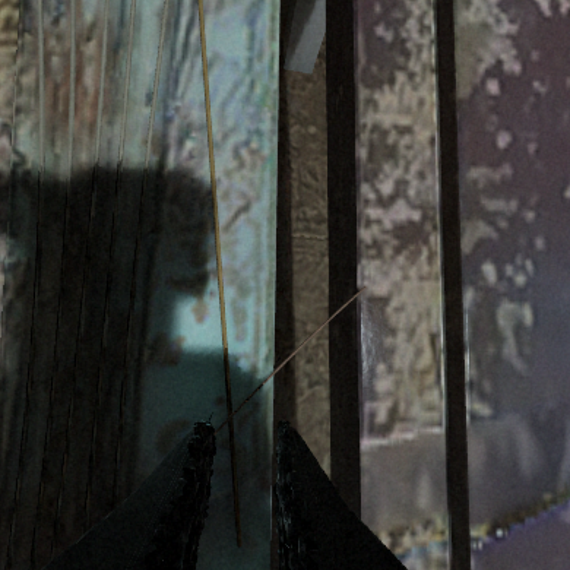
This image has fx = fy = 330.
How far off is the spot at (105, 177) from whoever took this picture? about 11.6 cm
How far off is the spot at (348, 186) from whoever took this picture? about 14.6 cm
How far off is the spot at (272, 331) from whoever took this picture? about 12.5 cm
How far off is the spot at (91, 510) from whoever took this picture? about 11.4 cm
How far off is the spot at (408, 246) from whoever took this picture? about 14.0 cm
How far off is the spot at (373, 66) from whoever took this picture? about 14.0 cm
